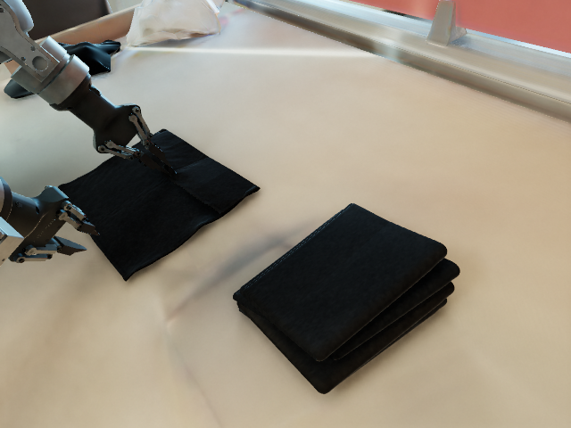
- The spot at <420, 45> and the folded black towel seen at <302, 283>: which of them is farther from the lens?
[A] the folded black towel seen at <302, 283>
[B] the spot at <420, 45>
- [B] the spot at <420, 45>
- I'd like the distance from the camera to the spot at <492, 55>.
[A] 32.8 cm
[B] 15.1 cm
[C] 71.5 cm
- [C] 71.5 cm
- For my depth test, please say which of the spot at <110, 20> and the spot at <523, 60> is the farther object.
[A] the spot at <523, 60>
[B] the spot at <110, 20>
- [B] the spot at <110, 20>
